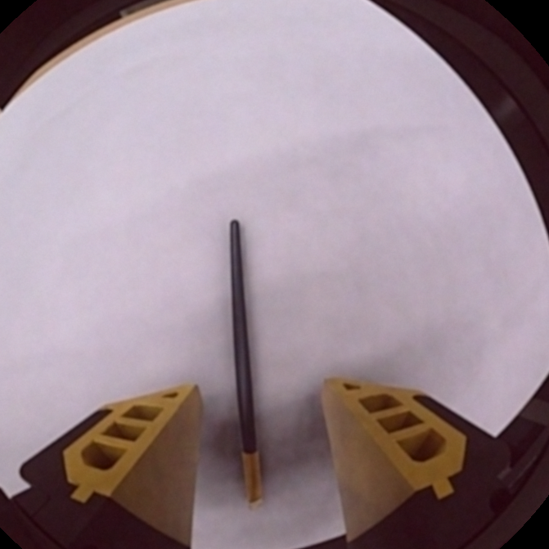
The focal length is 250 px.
How far is the black brush at pixel (241, 338) from where the picture was taken?
Answer:
The depth is 10.0 cm.
The point at (233, 459) closer than the point at (352, 51)? (yes/no)
Answer:
Yes.
Is the point at (263, 465) less than 20 cm out from the lens? (yes/no)
Answer:
Yes.
